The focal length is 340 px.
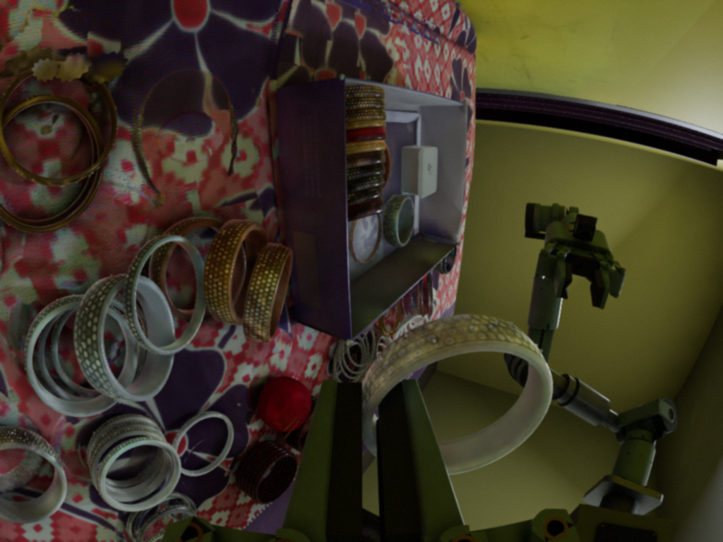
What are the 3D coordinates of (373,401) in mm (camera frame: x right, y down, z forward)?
(3, 37, 90)

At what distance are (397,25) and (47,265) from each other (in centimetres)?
42.6

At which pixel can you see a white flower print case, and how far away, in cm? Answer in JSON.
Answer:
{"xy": [416, 173], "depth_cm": 41.3}

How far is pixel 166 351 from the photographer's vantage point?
0.156 meters

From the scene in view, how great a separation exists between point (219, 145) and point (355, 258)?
199 mm

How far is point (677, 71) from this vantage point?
40.4cm

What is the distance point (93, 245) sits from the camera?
142 millimetres

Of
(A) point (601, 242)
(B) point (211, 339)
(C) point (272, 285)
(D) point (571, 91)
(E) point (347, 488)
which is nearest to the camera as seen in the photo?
(E) point (347, 488)

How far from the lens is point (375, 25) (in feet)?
1.001

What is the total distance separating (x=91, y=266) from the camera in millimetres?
143

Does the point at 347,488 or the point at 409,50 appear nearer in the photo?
the point at 347,488

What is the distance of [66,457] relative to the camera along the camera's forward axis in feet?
0.431

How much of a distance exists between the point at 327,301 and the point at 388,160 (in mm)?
177

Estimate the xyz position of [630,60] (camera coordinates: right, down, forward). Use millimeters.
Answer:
(577, -451, 459)

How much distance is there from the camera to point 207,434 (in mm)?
240

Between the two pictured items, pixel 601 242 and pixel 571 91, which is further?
pixel 571 91

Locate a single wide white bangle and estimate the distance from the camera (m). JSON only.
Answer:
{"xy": [429, 351], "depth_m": 0.084}

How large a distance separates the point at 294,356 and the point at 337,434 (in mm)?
252

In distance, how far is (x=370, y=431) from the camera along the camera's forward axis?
95mm
